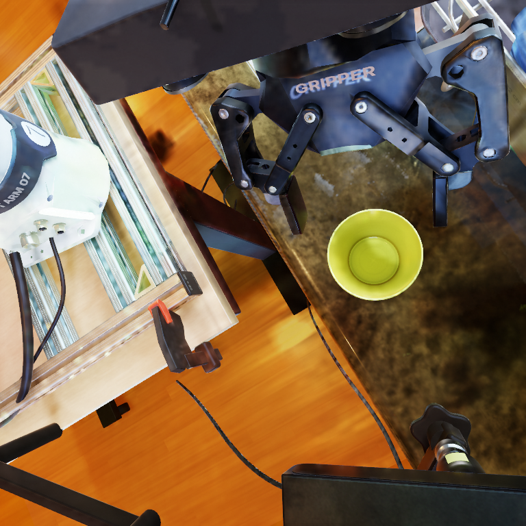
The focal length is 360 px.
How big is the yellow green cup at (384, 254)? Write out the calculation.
Actual size ≈ 7.7 cm
Edge pixels: (327, 254), (423, 254)
Apparent size = 423 - 327 = 96 px
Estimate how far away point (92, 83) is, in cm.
11.1
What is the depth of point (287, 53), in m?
0.15
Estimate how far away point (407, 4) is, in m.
0.08
